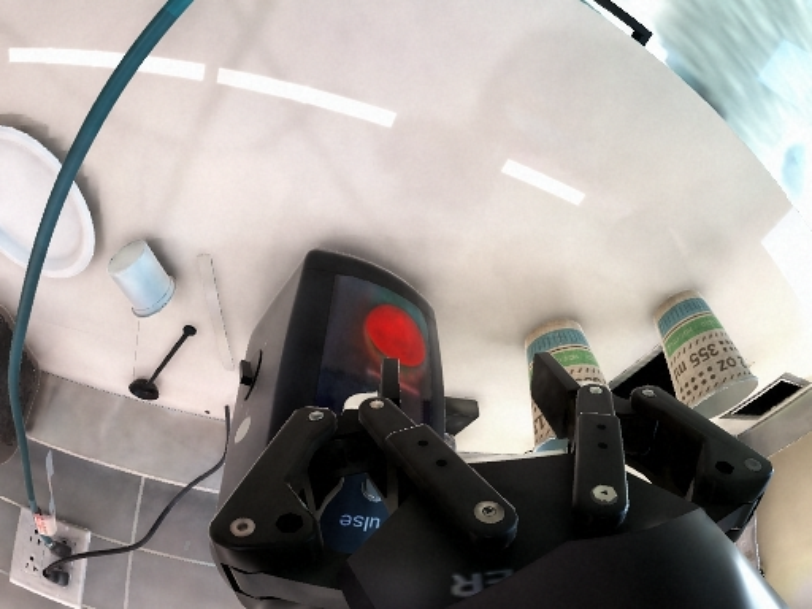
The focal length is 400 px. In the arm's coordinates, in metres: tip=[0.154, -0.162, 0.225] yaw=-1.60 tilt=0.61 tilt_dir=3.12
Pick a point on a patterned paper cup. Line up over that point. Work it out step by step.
Patterned paper cup: pixel (723, 373)
Spot straight below the gripper: (438, 198)
Error right in the picture: about 0.247 m
Error up in the picture: about -0.088 m
Picture right, in the arm's axes = (cos(yaw), sin(yaw)) = (cos(-1.60), sin(-1.60)) = (-0.029, -1.000)
Picture up, in the arm's axes = (-sin(yaw), cos(yaw)) = (1.000, -0.029)
Move = error right * picture right + error up * picture up = 0.247 * (-0.029, -1.000) + (-0.088) * (1.000, -0.029) = (-0.095, -0.244) m
Goal = tip + move = (0.154, -0.162) + (-0.095, -0.244) = (0.059, -0.406) m
Length of the move = sqrt((-0.095)^2 + (-0.244)^2) = 0.262 m
Lined up to begin with (within 0.02 m)? 0.262 >= 0.02, so no
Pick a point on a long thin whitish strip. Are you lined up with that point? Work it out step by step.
Long thin whitish strip: pixel (218, 325)
Spot straight below the gripper: (438, 198)
Error right in the picture: about -0.194 m
Error up in the picture: about -0.129 m
Picture right, in the arm's axes = (cos(yaw), sin(yaw)) = (cos(-1.60), sin(-1.60)) = (-0.029, -1.000)
Picture up, in the arm's axes = (-sin(yaw), cos(yaw)) = (1.000, -0.029)
Move = error right * picture right + error up * picture up = -0.194 * (-0.029, -1.000) + (-0.129) * (1.000, -0.029) = (-0.123, 0.198) m
Goal = tip + move = (0.154, -0.162) + (-0.123, 0.198) = (0.031, 0.036) m
Length of the move = sqrt((-0.123)^2 + 0.198^2) = 0.233 m
Lined up (within 0.02 m)? 0.233 >= 0.02, so no
